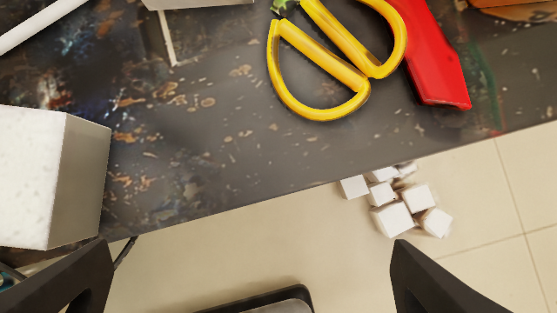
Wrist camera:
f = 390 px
Input: What advance is still needed to bring the fingertips level with the white glue stick? Answer in a sentence.
Output: The along-axis distance from the fingertips to the white glue stick works out to 20.8 cm.
Input: Give me the fingertip distance to the yellow handled scissors. Answer in a sentence.
Output: Distance from the claw tips to the yellow handled scissors is estimated at 19.3 cm.
Input: How much farther forward along the tool axis is the black cord @ x=118, y=260 than the fingertips? Answer in a sentence.
Output: The axial distance from the jaws to the black cord @ x=118, y=260 is 12.8 cm.
Input: The black cord @ x=118, y=260 is to the right of the end effector, true?
Output: no
Input: what's the side-to-side gap from the fingers to the white glue stick
Answer in a sentence.
Output: The sideways correction needed to align the end effector with the white glue stick is 16.3 cm left.
Input: Would lining up on pixel x=4, y=169 mean heading right?
Output: no
Input: What's the lateral misalignment of pixel x=412, y=135 relative to the jaws? Answer in a sentence.
Output: To be in line with pixel x=412, y=135, the fingertips should slide 10.9 cm right.
